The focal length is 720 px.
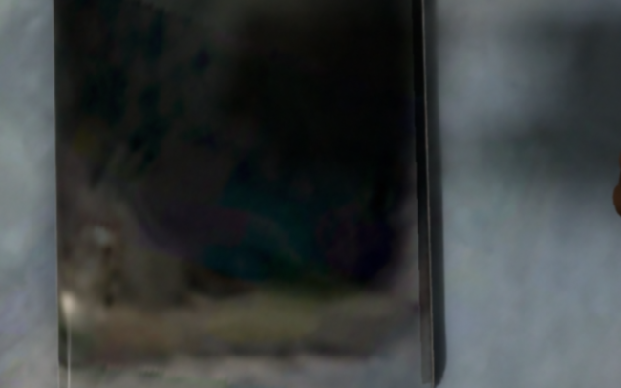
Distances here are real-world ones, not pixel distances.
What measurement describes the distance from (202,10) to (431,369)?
87mm

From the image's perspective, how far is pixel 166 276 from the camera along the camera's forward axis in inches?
5.71

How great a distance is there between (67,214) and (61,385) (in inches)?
1.38

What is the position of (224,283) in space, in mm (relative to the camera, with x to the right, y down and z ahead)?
(-18, 18, 145)

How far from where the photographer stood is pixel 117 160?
145mm

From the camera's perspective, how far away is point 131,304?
145mm

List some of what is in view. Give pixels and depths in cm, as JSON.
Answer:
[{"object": "smartphone", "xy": [274, 161], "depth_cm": 14.6}]

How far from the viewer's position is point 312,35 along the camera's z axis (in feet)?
0.481

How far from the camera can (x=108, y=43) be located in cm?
14.5

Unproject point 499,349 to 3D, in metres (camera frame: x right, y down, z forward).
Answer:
(0.041, 0.034, 0.157)

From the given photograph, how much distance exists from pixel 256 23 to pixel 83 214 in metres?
0.053

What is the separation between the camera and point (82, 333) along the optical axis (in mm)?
144

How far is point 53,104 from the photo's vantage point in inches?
6.09

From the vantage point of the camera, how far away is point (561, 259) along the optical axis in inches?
6.23
